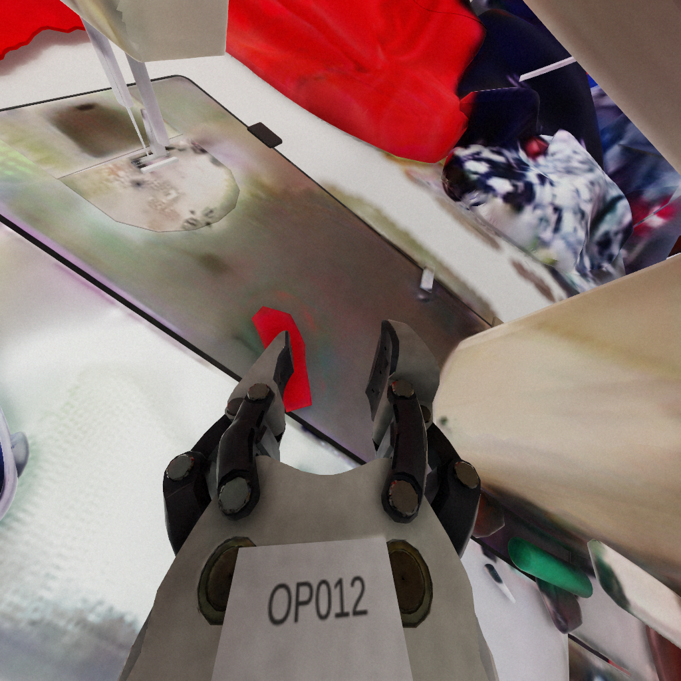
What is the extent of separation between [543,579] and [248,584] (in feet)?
0.655

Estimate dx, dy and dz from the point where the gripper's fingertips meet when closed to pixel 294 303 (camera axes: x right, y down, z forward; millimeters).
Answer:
(-28, -24, 18)

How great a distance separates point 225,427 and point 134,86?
265 millimetres

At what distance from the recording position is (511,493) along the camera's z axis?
0.131 metres

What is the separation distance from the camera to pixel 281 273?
15.3cm

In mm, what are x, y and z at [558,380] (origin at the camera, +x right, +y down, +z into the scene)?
(105, 19, 101)

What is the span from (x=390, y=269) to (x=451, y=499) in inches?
6.80

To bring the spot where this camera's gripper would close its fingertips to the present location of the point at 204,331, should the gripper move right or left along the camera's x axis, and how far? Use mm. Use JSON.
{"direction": "left", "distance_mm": 75}

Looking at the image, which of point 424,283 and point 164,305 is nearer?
point 164,305

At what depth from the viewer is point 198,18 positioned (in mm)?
84

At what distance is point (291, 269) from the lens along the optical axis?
6.19 inches

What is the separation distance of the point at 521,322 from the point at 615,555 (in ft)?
0.385

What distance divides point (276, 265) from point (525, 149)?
431 mm

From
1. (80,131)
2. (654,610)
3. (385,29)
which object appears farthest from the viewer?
(385,29)

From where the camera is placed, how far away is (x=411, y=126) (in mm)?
233

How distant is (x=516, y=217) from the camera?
0.903 ft

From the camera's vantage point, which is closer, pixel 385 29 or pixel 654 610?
pixel 654 610

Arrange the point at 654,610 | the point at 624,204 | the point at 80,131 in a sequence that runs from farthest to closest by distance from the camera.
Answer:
the point at 624,204 > the point at 80,131 > the point at 654,610

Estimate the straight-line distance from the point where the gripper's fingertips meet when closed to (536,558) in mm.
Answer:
188

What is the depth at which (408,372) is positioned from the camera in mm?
83

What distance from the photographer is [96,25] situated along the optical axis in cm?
7.6

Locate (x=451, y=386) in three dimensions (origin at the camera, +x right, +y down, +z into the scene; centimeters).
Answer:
(8.5, 3.6, 16.2)

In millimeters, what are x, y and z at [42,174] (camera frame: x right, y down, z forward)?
(-170, -94, 120)

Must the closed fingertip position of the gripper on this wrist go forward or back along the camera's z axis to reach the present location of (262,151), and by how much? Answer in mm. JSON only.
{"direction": "forward", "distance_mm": 54}

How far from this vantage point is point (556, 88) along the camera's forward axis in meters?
0.366

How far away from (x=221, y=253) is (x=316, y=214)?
8.9 cm

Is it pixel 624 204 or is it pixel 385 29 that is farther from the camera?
pixel 624 204
